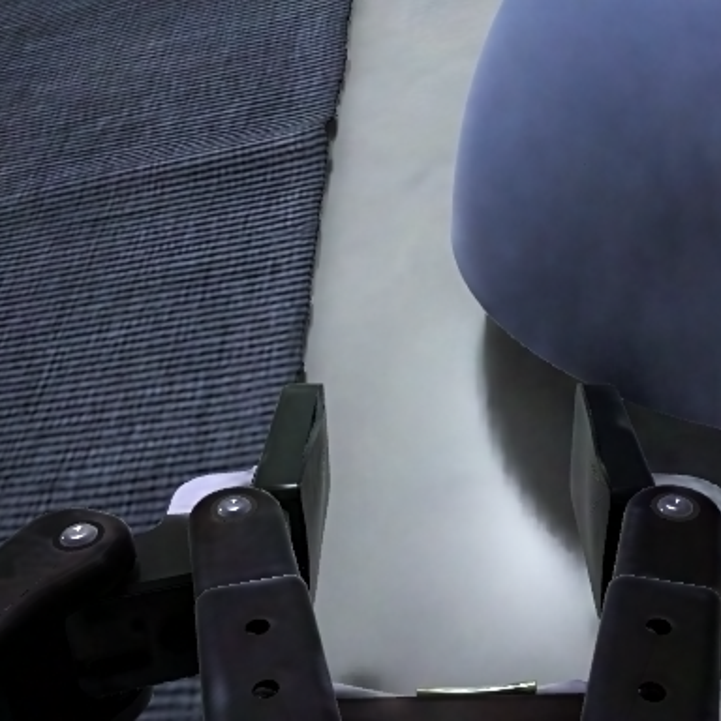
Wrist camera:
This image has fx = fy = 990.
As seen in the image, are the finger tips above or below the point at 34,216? below
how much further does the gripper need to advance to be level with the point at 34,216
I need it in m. approx. 0.149 m
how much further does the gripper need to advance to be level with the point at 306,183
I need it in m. approx. 0.131 m
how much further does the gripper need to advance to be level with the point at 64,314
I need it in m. approx. 0.101 m
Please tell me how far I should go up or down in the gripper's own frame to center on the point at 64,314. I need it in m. 0.019 m down
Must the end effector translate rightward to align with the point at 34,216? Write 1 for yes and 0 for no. 0
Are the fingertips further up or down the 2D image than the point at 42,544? up
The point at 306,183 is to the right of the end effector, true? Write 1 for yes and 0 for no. 0
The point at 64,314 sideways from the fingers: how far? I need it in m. 0.104 m to the left
